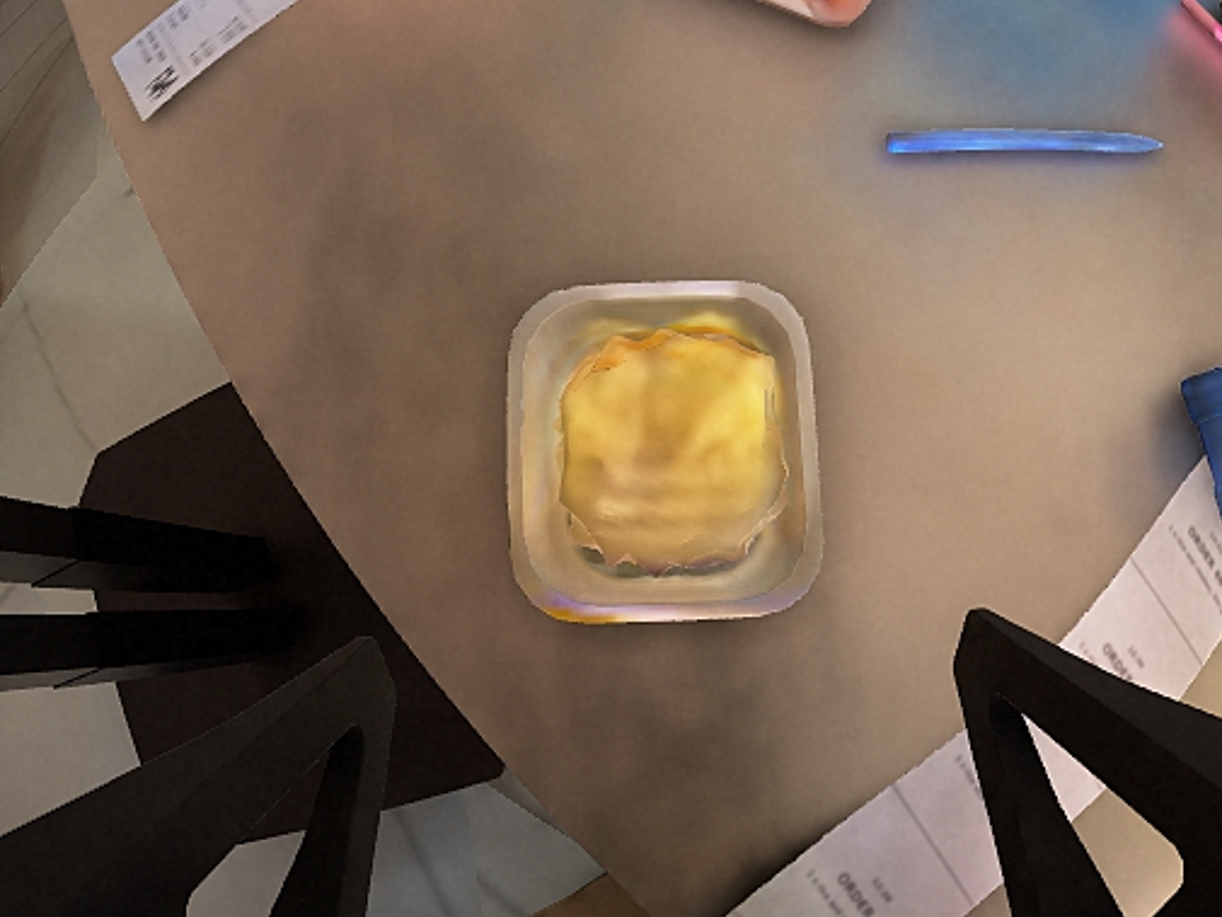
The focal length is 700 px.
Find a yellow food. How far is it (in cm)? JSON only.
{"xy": [688, 446], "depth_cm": 17.7}
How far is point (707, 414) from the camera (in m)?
0.18
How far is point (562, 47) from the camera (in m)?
0.24
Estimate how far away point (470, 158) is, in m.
0.23
